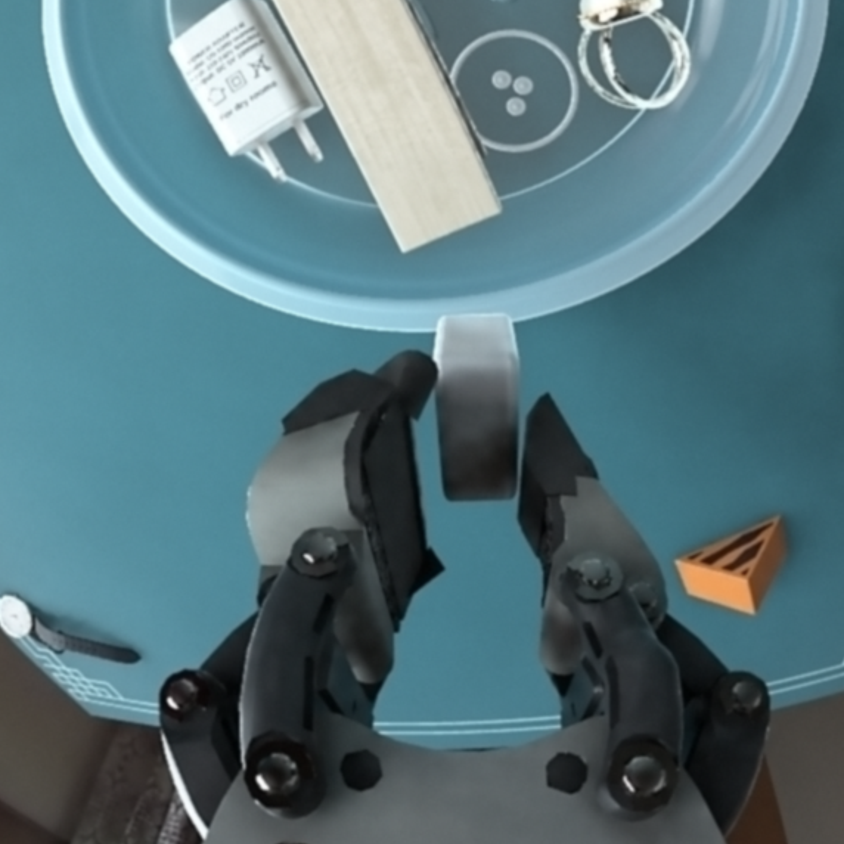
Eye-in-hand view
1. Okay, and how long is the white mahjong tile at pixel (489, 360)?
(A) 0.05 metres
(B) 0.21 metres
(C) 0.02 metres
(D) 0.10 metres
A
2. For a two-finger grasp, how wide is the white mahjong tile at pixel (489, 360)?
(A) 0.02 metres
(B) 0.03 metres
A
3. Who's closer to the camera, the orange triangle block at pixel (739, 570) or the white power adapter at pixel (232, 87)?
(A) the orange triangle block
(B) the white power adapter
B
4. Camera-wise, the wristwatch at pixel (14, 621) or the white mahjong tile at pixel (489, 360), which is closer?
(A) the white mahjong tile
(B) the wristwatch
A
